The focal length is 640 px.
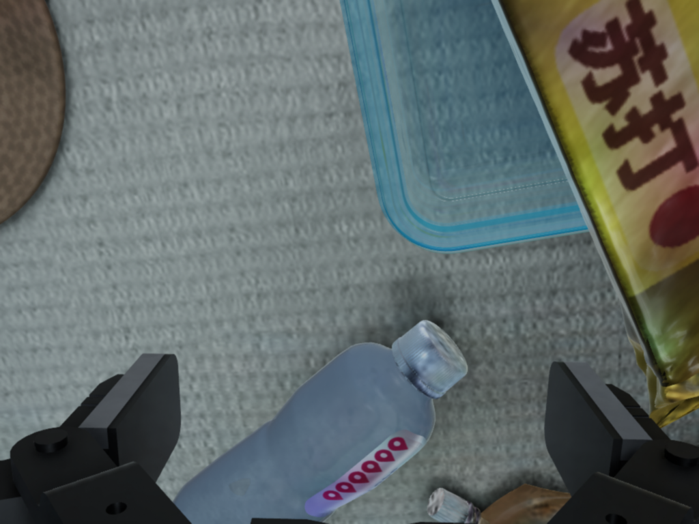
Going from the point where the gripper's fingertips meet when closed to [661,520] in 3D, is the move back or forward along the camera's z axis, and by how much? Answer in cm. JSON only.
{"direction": "back", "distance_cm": 7.6}

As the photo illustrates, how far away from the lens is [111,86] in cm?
27.0

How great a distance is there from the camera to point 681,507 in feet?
0.266

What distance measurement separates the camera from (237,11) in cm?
25.6

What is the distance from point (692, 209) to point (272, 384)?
0.698ft

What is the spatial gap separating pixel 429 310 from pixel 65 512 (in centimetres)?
23.2

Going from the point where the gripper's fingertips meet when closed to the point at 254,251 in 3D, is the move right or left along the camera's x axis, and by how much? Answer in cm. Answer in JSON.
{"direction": "left", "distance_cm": 4.7}

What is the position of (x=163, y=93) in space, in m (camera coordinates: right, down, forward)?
(-0.078, -0.071, 0.270)

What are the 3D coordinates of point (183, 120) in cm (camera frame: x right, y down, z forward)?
(-7.1, -6.0, 27.3)

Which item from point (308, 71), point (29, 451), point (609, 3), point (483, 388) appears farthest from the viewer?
point (483, 388)

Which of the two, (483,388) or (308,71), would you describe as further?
(483,388)

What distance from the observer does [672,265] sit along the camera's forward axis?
0.564ft

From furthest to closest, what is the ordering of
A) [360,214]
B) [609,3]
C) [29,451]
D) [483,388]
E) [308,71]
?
[483,388], [360,214], [308,71], [609,3], [29,451]

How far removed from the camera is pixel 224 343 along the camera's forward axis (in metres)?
0.313

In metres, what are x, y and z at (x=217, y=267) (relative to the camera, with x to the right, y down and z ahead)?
(-0.061, 0.002, 0.298)

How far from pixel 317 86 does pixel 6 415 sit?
23.8 cm

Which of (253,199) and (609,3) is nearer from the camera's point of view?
(609,3)

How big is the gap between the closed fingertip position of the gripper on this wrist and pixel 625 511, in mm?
80

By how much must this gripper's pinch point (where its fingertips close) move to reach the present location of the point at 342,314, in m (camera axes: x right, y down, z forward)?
(-0.007, -0.005, 0.149)

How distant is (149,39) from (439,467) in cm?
24.6

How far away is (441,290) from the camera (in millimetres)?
295

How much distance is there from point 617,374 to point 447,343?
0.302 feet

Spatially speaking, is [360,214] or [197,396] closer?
[360,214]

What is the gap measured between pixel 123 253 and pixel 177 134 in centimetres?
6.3

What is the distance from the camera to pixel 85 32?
0.861 ft

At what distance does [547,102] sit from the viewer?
0.526 feet

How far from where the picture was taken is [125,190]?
0.941ft
